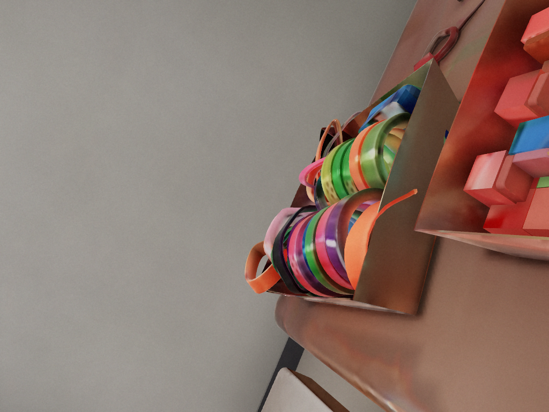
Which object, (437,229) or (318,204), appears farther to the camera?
(318,204)

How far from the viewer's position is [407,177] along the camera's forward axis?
177 millimetres

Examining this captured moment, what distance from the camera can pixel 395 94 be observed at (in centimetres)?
19.3

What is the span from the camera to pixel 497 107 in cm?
14.1

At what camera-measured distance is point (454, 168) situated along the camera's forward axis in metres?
0.14

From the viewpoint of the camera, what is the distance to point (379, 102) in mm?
240

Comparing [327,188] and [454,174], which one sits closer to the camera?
[454,174]

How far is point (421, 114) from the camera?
0.18m

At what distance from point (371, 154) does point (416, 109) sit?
3.3cm

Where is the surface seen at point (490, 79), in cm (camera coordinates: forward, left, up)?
(15.0, -9.0, 5.3)

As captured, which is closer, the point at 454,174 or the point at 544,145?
the point at 544,145

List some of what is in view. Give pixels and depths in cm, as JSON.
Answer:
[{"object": "black ring", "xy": [292, 282], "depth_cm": 21.6}, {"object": "light green tape", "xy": [371, 150], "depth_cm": 18.4}, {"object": "orange bracelet", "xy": [335, 121], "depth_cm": 26.3}, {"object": "red block", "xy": [487, 181], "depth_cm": 12.7}]

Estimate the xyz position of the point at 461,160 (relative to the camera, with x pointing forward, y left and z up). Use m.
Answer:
(0.144, -0.074, 0.018)

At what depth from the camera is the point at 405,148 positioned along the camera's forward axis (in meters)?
0.18

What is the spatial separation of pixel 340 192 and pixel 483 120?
0.09 m

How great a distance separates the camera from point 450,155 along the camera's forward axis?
5.68 inches

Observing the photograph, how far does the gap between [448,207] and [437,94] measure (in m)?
0.08
